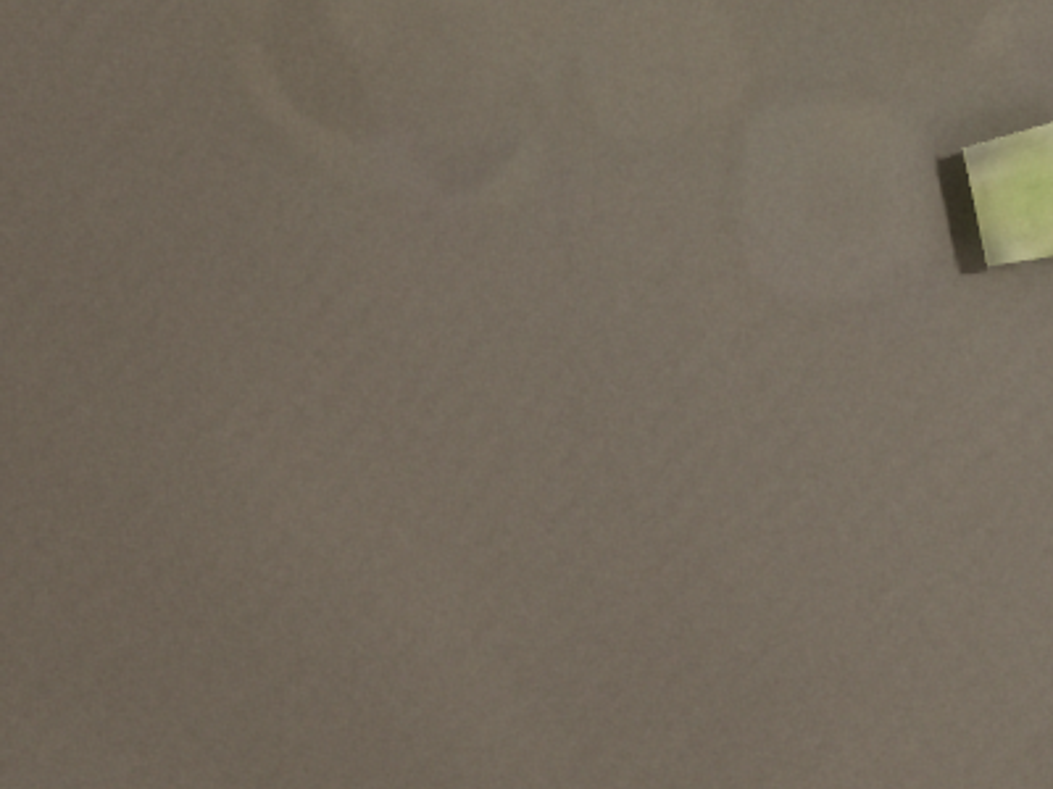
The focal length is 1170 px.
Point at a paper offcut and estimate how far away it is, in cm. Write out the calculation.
Position in the image: (1006, 180)
Endpoints: (1025, 131), (1050, 256)
Apparent span = √((1050 - 1025)² + (256 - 131)²) = 127 px
Real span ≈ 1.0 cm
Distance from the camera = focal length · real span / apparent span = 1170 · 1.0 / 127 = 9.2 cm
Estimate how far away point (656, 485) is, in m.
0.105
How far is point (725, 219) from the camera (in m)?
0.098
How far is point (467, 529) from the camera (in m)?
0.106
